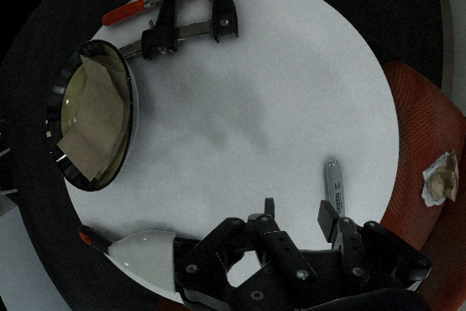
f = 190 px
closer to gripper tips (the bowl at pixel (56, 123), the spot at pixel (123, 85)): The spot at pixel (123, 85).
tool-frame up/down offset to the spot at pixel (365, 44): 193 millimeters up.
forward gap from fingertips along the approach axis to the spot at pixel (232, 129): 76 millimeters.
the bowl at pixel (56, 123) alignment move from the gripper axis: 350 millimeters left, 108 millimeters up.
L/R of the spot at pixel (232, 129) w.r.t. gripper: Left.
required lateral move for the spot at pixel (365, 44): Right.
